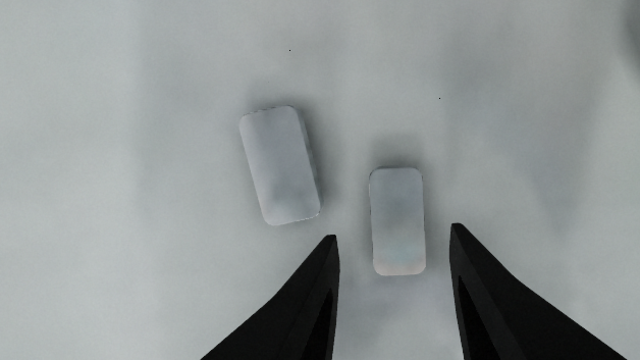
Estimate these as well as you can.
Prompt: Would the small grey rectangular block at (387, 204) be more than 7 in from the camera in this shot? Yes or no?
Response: no

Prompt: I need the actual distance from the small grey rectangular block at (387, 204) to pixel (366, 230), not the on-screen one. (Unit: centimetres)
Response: ~1.5 cm

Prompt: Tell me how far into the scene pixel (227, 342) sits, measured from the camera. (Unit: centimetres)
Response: Roughly 7.0 cm from the viewpoint.

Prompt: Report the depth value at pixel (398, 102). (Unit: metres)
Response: Depth: 0.114 m.

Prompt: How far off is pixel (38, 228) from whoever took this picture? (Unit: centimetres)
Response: It's about 15.0 cm away.

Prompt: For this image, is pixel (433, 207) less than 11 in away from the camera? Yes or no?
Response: yes

